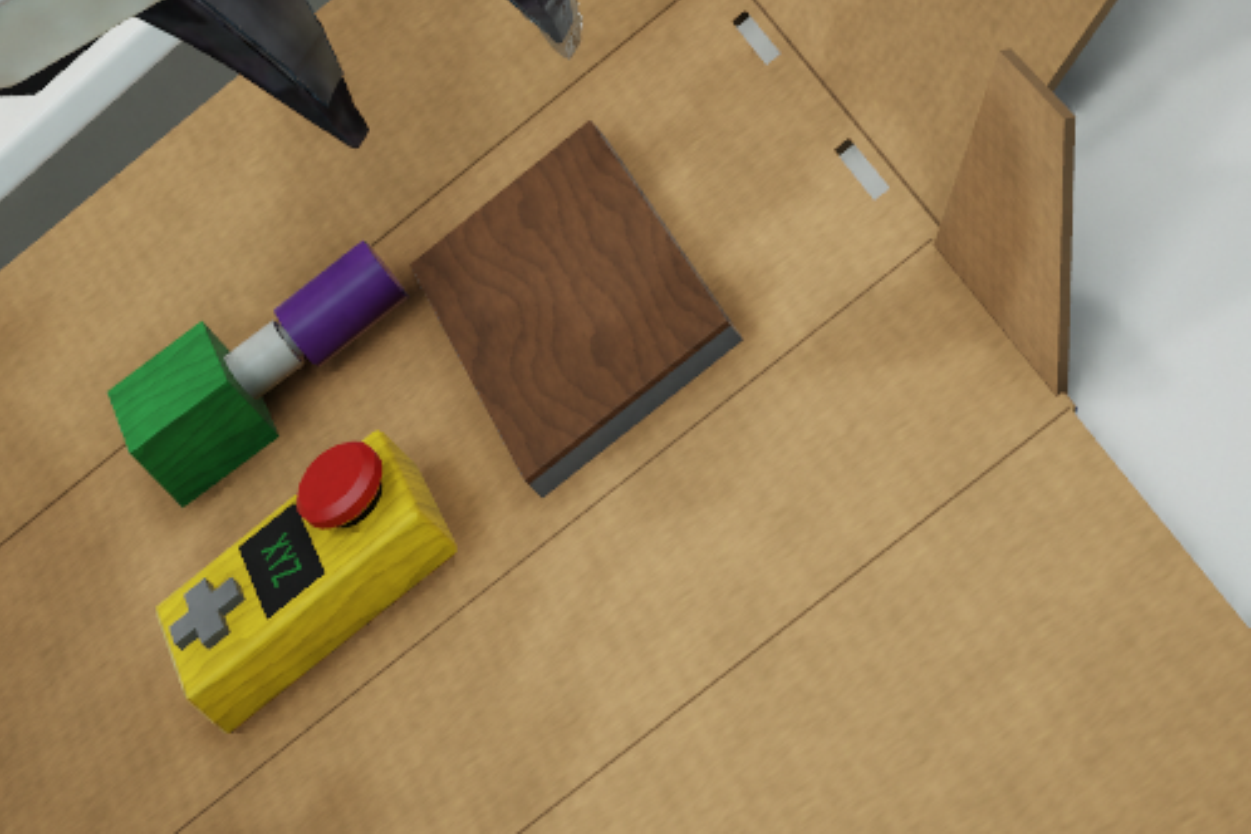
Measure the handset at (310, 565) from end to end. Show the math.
Physical span ~ 7.4 cm
Endpoints: (176, 673), (421, 477)
Span in the image = sqrt((421 - 176)**2 + (673 - 477)**2) = 314 px
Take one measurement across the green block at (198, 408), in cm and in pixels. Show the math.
Physical span ~ 5.1 cm
Endpoints: (133, 458), (292, 339)
Span in the image = sqrt((292 - 133)**2 + (458 - 339)**2) = 199 px
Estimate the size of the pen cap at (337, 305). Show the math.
Physical span ~ 3.1 cm
Endpoints: (294, 340), (389, 266)
Span in the image = sqrt((389 - 294)**2 + (340 - 266)**2) = 120 px
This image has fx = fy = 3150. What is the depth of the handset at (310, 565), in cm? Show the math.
Depth = focal length * physical span / span in the image = 3150 * 7.4 / 314 = 74.2 cm
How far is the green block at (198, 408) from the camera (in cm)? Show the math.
Depth = focal length * physical span / span in the image = 3150 * 5.1 / 199 = 80.7 cm
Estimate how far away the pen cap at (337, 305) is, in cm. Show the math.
Depth = focal length * physical span / span in the image = 3150 * 3.1 / 120 = 81.4 cm
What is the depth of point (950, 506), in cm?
65.6
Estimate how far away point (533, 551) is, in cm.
72.5
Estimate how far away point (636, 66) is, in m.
0.823
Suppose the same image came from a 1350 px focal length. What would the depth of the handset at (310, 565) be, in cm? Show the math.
Depth = focal length * physical span / span in the image = 1350 * 7.4 / 314 = 31.8 cm
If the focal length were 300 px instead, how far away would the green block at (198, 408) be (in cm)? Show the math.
Depth = focal length * physical span / span in the image = 300 * 5.1 / 199 = 7.7 cm
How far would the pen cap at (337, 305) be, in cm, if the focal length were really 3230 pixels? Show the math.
Depth = focal length * physical span / span in the image = 3230 * 3.1 / 120 = 83.4 cm
